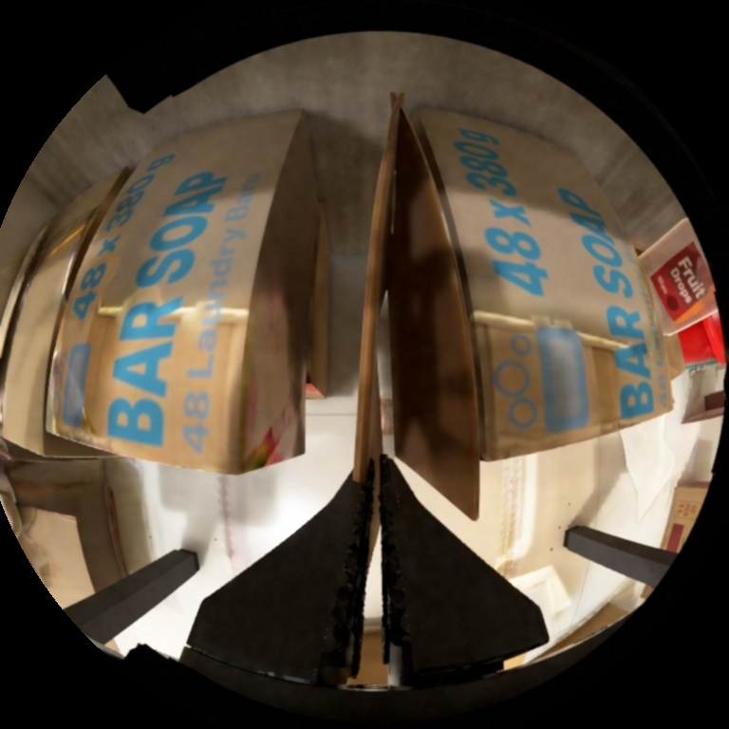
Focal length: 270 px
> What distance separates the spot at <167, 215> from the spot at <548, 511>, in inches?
26.0
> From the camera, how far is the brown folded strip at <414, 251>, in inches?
7.9
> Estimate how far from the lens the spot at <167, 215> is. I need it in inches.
5.4
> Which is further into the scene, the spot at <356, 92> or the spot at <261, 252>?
spot at <356, 92>
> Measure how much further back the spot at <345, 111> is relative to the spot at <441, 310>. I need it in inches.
2.0
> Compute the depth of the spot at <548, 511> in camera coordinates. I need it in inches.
14.4
